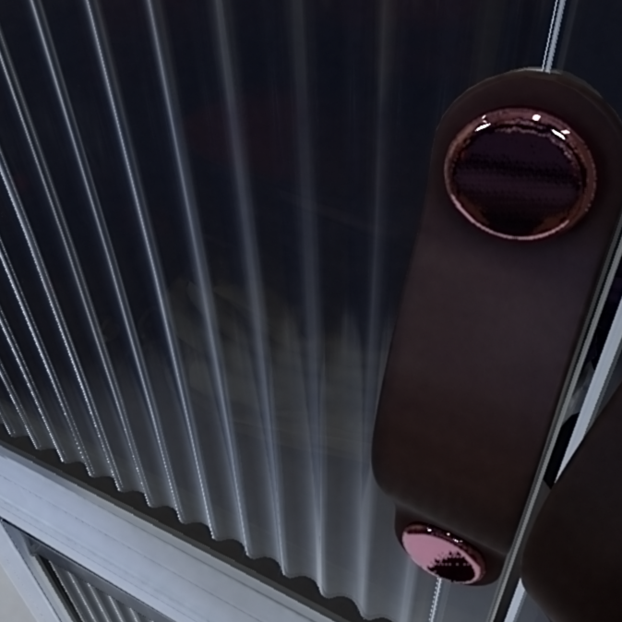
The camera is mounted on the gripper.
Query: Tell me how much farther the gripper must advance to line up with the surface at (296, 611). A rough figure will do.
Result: 3 inches
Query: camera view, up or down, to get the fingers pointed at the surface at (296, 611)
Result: Down
